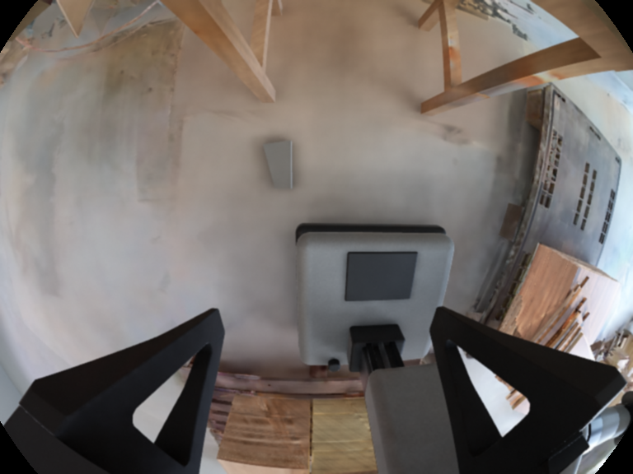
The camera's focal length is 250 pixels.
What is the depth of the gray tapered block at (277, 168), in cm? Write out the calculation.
Real size ≈ 14.2 cm
Endpoints: (277, 142), (277, 188)
Apparent size = 188 - 142 = 46 px
Depth = focal length × real size / apparent size = 250 × 14.2 / 46 = 77.2 cm
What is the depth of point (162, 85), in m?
0.68
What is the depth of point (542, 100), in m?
0.60
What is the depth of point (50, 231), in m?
0.83
